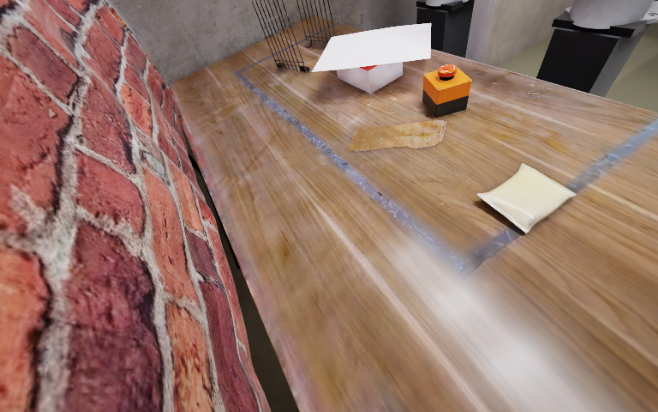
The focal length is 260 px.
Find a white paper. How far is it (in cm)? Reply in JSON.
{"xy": [390, 39], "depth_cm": 67.9}
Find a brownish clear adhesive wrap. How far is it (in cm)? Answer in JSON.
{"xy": [427, 129], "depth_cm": 55.3}
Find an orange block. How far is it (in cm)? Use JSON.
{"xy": [441, 86], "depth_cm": 52.7}
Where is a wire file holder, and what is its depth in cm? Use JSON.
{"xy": [281, 65], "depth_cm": 91.6}
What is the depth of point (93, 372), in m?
0.134
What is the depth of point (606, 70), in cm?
67.3
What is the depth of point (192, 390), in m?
0.195
